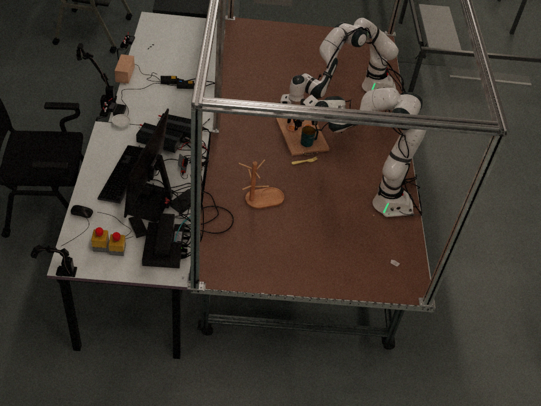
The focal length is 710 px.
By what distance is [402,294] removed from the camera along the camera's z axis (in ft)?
11.61

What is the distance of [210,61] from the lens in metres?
4.73

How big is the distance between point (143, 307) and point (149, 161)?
41.39 inches

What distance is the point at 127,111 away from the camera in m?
4.31

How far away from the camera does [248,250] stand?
364.3 centimetres

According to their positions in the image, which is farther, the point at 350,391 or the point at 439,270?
the point at 350,391

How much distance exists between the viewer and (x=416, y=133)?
3.46 metres

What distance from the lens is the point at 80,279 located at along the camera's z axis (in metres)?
3.45

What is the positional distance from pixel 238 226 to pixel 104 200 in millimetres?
728

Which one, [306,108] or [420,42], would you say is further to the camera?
[420,42]

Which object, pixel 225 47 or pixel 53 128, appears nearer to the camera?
pixel 225 47

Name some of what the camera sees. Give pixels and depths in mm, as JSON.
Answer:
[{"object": "light brown box", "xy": [128, 64], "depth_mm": 4482}, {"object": "monitor", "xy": [145, 168], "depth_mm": 3563}, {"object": "black box", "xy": [157, 254], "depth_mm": 3491}, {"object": "emergency stop button", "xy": [119, 247], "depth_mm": 3507}, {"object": "wooden mug tree", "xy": [262, 198], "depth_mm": 3888}]

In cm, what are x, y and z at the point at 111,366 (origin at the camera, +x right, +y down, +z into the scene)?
(-88.1, 90.8, 394.5)

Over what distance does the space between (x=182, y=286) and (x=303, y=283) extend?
0.60 m

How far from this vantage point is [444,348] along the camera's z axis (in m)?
4.23

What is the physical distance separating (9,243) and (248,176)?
5.347 feet

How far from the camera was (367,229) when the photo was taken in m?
3.82

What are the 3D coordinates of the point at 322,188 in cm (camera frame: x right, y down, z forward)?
(29.0, -8.2, 399.7)
